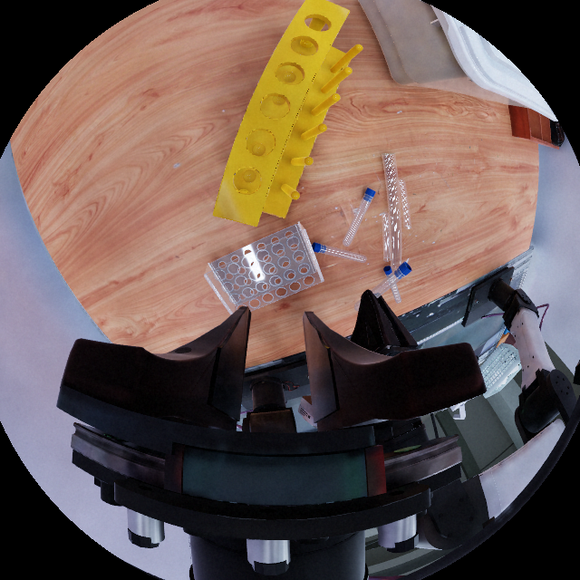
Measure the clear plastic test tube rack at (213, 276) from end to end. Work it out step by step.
Real size: about 13.2 cm
Edge pixels: (215, 294), (313, 250)
Size in the image = sqrt((313 - 215)^2 + (294 - 250)^2) = 107 px
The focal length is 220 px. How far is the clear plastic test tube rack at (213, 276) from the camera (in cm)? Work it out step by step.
Distance = focal length * real size / size in the image = 220 * 13.2 / 107 = 27.1 cm
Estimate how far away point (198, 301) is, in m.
0.31
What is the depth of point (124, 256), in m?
0.25
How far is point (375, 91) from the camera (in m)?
0.18
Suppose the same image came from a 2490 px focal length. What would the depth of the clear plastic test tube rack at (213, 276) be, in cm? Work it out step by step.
Distance = focal length * real size / size in the image = 2490 * 13.2 / 107 = 307.2 cm
